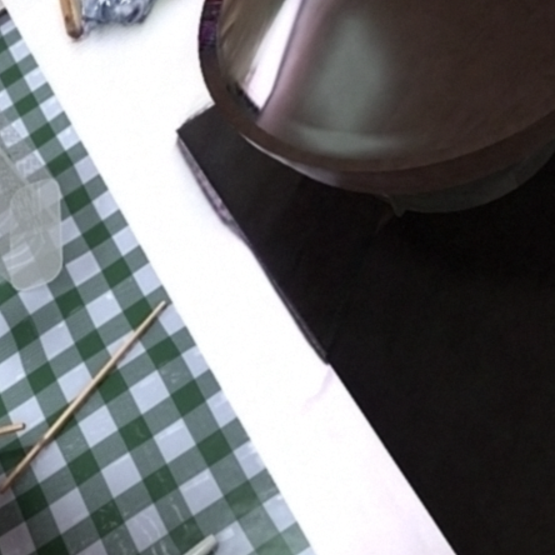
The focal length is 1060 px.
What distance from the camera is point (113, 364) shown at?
3.394ft

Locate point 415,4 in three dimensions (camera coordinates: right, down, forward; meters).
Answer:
(0.098, -0.192, 0.774)

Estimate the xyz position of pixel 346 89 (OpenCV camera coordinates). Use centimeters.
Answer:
(5.1, -13.5, 78.4)

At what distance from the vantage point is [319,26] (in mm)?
804

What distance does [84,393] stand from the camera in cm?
102.5

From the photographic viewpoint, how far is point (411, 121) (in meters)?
0.76

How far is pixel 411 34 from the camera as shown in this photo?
769mm

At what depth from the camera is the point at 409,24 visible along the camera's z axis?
0.77m

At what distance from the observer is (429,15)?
767mm

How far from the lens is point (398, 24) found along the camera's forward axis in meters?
0.77
